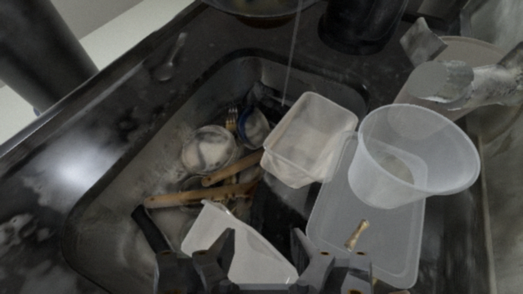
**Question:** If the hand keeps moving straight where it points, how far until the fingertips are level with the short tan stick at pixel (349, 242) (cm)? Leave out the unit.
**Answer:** 5.8

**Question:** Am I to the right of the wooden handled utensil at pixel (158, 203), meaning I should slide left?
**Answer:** Yes.

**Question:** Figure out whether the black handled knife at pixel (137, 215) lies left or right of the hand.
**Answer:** left

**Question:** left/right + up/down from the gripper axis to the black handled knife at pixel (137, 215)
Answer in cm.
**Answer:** 20.3 to the left, then 1.3 down

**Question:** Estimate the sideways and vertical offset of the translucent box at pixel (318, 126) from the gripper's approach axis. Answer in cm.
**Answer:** 11.6 to the right, then 14.8 up

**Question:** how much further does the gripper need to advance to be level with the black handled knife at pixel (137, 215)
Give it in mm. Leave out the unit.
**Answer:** 171

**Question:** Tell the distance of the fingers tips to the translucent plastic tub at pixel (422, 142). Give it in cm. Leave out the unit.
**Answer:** 22.6

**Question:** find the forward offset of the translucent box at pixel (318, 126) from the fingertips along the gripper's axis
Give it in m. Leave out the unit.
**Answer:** 0.248

